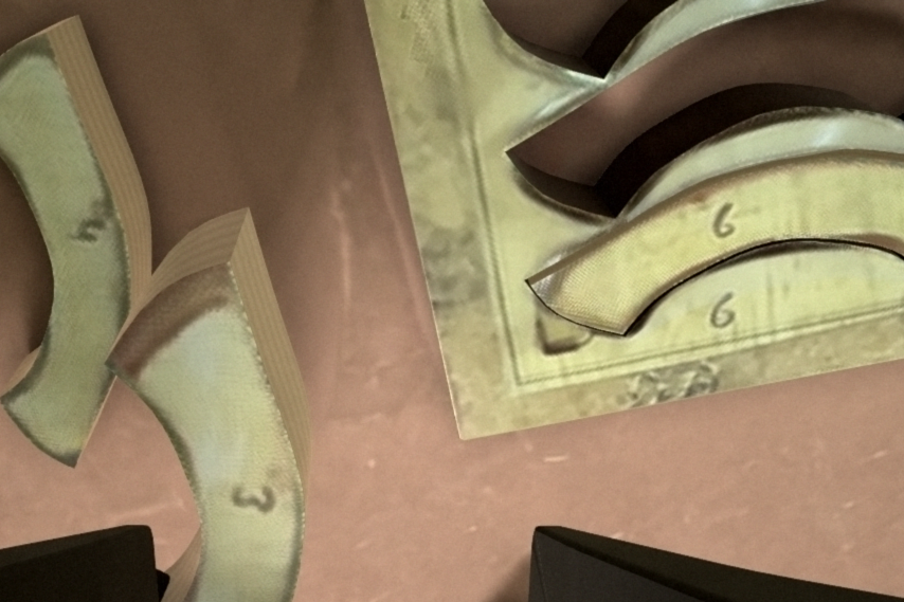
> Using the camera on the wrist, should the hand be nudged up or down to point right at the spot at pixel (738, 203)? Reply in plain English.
In the wrist camera image, pointing straight at the spot at pixel (738, 203) requires the gripper to move up.
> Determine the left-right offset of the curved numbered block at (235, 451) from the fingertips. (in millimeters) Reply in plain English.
Seen from the wrist camera, the curved numbered block at (235, 451) is offset from the fingertips by 17 millimetres to the left.
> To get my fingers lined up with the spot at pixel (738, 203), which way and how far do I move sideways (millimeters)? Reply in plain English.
The left/right displacement of the spot at pixel (738, 203) relative to the tool tip is 75 millimetres to the right.
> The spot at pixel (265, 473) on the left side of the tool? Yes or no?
yes
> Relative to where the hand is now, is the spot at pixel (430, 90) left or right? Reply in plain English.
Compared with the jaws, the spot at pixel (430, 90) is off to the right.
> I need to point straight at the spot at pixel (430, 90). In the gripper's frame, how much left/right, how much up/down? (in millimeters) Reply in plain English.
In the tool frame, pointing the fingers straight at the spot at pixel (430, 90) calls for a shift of 13 millimetres to the right and 51 millimetres up.
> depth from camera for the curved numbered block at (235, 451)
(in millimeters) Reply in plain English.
The camera is separated from the curved numbered block at (235, 451) by 124 millimetres.
